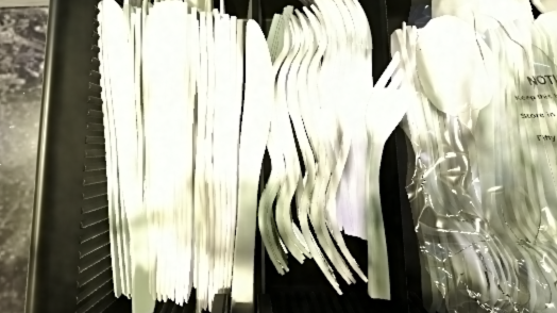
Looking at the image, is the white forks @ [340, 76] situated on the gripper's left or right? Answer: Right.
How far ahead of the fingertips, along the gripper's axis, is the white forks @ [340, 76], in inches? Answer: 0.3 inches.
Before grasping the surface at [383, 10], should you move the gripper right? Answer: Yes.
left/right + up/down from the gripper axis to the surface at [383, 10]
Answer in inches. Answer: Right by 3.4 inches, then up by 6.8 inches.
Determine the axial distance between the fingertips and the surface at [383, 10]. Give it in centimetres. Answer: 1.4 centimetres.
